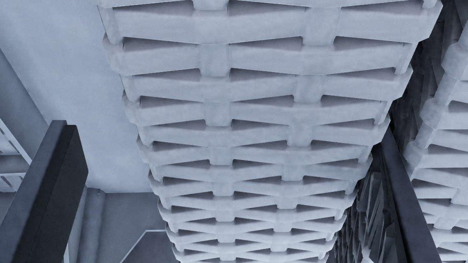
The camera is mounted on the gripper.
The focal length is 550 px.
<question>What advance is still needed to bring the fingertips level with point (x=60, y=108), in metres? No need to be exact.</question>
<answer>It's 0.07 metres.</answer>
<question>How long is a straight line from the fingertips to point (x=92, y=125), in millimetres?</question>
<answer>About 111 millimetres straight-line.</answer>
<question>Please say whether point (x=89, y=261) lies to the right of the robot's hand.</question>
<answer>No</answer>
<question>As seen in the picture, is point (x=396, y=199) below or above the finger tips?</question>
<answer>Point (x=396, y=199) appears below the finger tips in the picture.</answer>
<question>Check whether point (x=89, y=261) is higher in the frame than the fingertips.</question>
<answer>No.</answer>
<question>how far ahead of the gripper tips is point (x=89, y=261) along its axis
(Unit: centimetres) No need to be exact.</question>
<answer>Around 6 centimetres forward.</answer>
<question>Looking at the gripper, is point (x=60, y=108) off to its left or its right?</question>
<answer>That's left.</answer>
